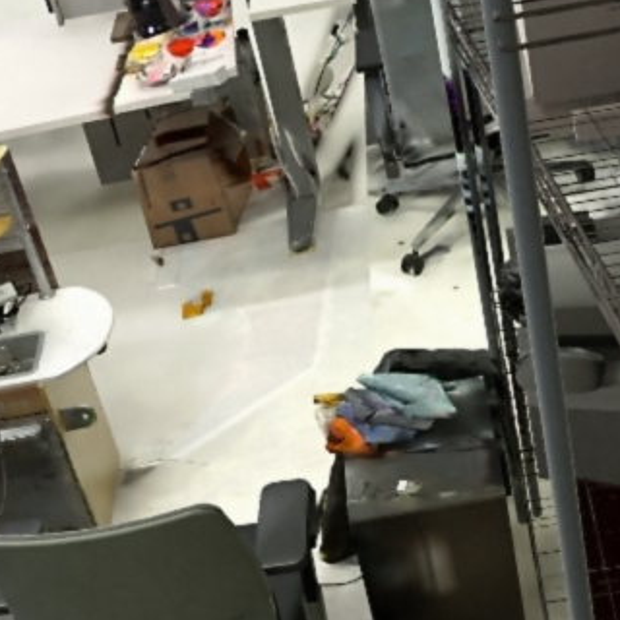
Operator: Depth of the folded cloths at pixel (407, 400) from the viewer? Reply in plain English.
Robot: It's about 3.38 m away.
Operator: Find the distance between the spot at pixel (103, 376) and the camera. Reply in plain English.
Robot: That's 4.66 m.
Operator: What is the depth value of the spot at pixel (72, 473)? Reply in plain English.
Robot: Somewhere near 3.85 m.
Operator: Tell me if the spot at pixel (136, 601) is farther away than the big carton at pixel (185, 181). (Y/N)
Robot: N.
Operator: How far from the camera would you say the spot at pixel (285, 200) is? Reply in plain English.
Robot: 5.31 m from the camera.
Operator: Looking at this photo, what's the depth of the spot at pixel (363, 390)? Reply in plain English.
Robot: It's 3.48 m away.
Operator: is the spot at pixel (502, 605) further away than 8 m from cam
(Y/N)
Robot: N.
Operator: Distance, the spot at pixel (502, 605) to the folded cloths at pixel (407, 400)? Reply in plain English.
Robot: approx 0.50 m
